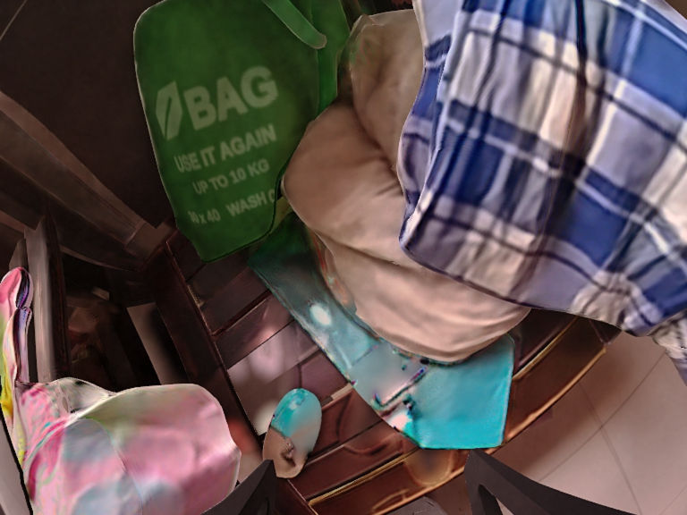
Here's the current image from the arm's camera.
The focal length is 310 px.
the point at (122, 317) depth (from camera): 0.51 m
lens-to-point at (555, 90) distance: 0.13 m
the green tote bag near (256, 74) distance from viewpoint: 0.26 m
